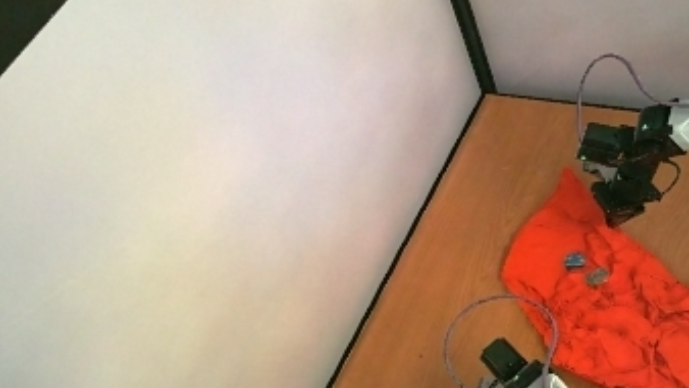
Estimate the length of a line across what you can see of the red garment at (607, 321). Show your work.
Actual size ~ 28.3 cm
Opposite edges: (570, 373), (656, 256)
Size in pixels = sqrt((656 - 570)**2 + (373 - 256)**2) = 145 px
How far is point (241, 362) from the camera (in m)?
1.07
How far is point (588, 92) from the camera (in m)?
1.43
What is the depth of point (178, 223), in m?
0.89
